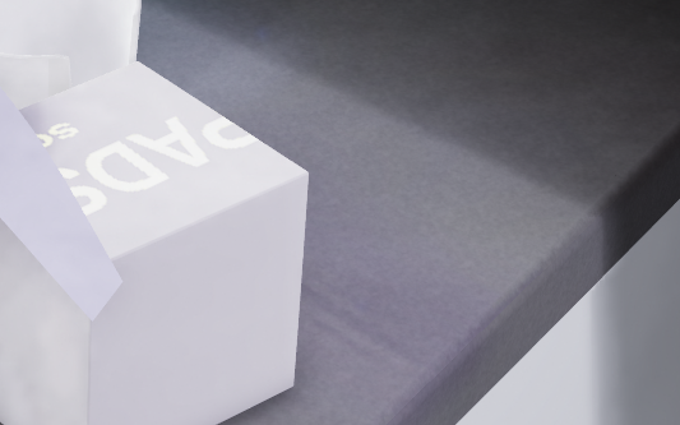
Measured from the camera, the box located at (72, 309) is 41.6 in away.
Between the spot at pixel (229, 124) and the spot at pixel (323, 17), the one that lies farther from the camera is the spot at pixel (323, 17).
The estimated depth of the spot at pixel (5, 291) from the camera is 42.7 in.
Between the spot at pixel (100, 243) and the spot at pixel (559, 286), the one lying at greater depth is the spot at pixel (559, 286).
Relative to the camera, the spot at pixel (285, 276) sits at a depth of 43.7 in.
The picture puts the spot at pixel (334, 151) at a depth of 49.4 in.
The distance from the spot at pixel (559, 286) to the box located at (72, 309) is 9.2 in.
